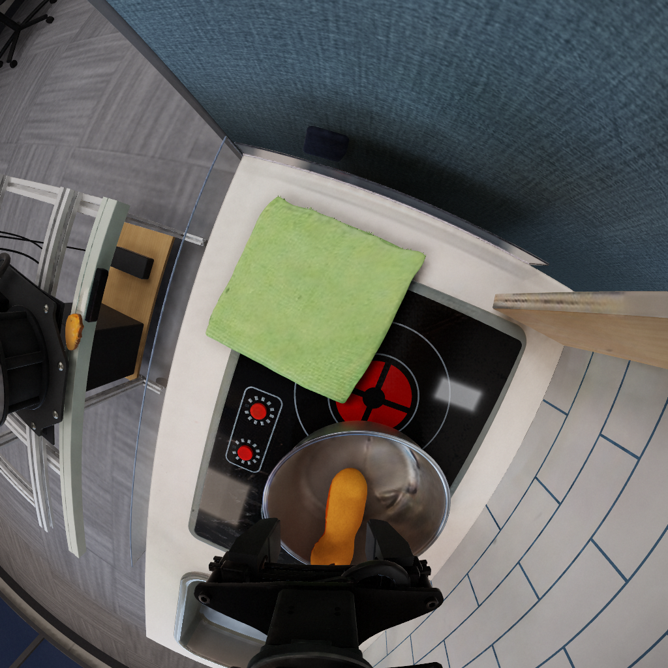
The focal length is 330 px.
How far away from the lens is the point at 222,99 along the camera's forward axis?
0.266 m

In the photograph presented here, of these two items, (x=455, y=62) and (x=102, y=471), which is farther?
(x=102, y=471)

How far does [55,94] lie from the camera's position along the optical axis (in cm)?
83.2

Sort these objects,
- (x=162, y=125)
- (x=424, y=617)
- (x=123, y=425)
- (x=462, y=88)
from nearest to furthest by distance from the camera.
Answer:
1. (x=462, y=88)
2. (x=424, y=617)
3. (x=162, y=125)
4. (x=123, y=425)

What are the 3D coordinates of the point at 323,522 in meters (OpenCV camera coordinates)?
(-0.008, 0.145, 0.223)

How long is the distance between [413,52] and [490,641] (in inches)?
14.57

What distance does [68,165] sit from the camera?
865mm

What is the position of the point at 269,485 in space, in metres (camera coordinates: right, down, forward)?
(-0.039, 0.091, 0.180)

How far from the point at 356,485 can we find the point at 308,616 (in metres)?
0.124

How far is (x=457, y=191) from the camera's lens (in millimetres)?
318

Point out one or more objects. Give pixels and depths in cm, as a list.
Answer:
- orange toy [346, 494]: 19.9 cm
- green cloth [331, 319]: 20.4 cm

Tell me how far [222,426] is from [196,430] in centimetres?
2.8

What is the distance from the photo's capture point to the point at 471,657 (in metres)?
0.129

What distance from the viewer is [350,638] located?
2.72 inches

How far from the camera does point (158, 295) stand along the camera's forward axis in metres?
0.890

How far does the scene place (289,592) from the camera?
9.5cm

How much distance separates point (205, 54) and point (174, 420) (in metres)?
0.305

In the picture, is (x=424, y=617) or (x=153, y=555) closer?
(x=424, y=617)
